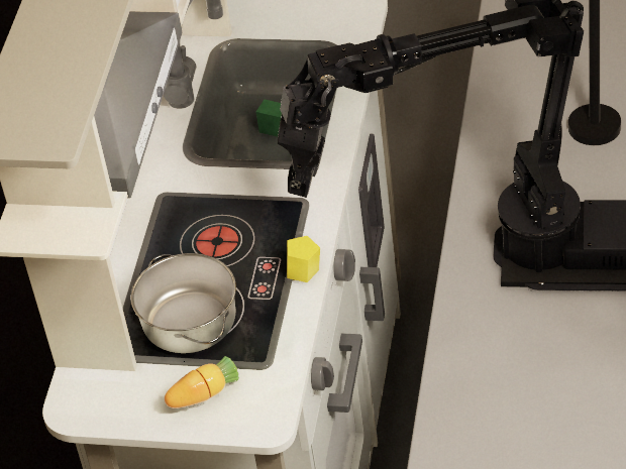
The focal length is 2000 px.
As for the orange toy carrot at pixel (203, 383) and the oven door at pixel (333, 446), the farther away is the oven door.
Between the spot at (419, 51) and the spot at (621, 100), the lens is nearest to the spot at (419, 51).
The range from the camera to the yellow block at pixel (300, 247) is 2.33 m.
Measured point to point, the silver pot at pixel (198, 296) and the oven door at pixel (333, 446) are 0.33 m apart.
